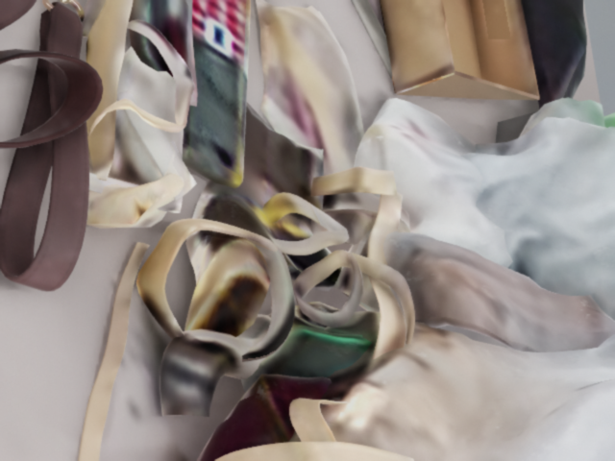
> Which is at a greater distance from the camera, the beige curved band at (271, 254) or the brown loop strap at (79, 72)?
beige curved band
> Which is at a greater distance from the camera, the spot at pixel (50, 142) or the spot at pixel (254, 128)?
spot at pixel (254, 128)
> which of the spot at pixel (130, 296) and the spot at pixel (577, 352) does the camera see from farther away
spot at pixel (577, 352)
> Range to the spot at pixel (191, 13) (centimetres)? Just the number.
67
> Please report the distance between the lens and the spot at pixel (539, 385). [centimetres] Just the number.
69
